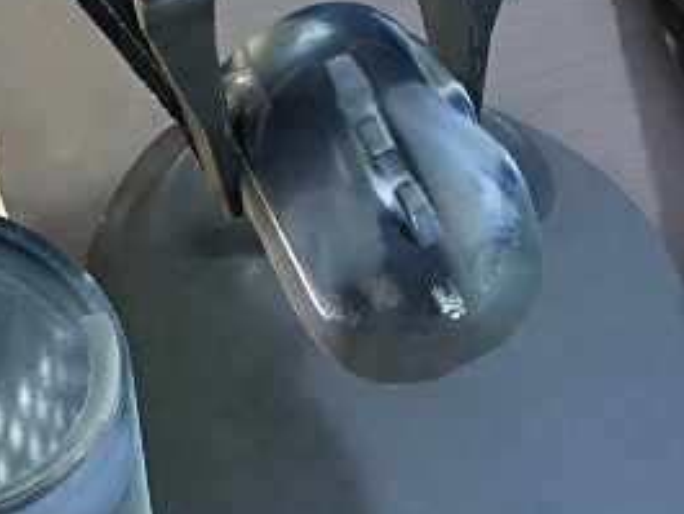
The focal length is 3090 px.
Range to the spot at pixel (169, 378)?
About 88.1 cm
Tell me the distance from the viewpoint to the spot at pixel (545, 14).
About 96.4 cm
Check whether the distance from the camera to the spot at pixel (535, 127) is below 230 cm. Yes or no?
Yes
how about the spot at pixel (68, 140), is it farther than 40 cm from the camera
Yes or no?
Yes
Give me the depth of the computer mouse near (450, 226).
About 78.9 cm
